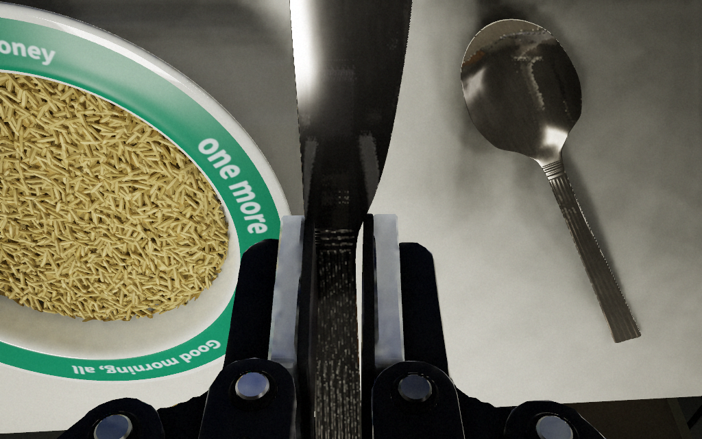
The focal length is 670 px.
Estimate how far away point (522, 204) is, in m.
0.273
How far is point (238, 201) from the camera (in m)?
0.214
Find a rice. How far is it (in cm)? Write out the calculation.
Position in the image: (157, 267)
Edge pixels: (130, 252), (201, 291)
Apparent size = √((201 − 130)² + (291 − 252)²) = 81 px
Real size ≈ 3.1 cm
Depth = focal length × real size / apparent size = 670 × 3.1 / 81 = 25.6 cm
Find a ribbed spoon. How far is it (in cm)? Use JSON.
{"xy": [529, 96], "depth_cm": 23.9}
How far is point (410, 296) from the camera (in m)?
0.117
